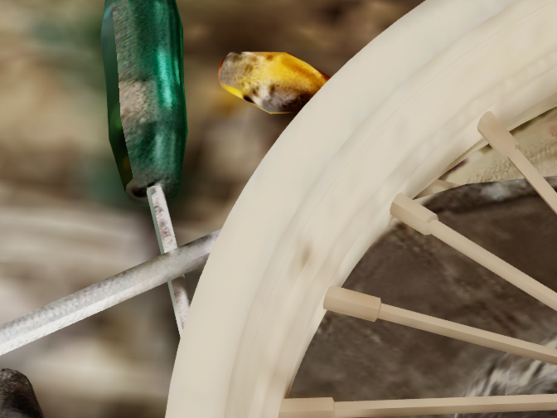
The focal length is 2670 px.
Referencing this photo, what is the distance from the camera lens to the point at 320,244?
0.60 m

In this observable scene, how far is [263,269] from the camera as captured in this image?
57.9 cm

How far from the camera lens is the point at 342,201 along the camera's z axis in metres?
0.61

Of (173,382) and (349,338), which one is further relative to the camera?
(349,338)

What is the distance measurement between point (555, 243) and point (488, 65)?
5.3 cm

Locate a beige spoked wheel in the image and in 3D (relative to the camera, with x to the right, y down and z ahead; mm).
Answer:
[254, 308], at (-5, 21, 571)

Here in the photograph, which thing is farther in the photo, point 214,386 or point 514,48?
point 514,48

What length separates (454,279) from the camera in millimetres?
666

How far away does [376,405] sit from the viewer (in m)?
0.58

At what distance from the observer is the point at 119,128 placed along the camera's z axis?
797 mm

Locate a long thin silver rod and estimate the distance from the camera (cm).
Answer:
[10, 336], 73.6 cm

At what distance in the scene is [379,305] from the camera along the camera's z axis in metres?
0.60

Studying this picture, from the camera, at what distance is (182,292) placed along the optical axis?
2.475ft

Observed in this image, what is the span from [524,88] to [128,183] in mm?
164

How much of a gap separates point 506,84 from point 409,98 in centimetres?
3.8

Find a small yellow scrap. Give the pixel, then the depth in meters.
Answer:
[259, 75], 0.814 meters

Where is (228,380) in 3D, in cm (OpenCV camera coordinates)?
(-1.0, 3.5, 55.3)

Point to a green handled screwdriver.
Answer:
[152,49]

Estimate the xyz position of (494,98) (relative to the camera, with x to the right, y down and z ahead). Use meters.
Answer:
(0.053, -0.027, 0.657)

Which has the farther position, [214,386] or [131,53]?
[131,53]

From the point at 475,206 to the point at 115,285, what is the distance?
116mm
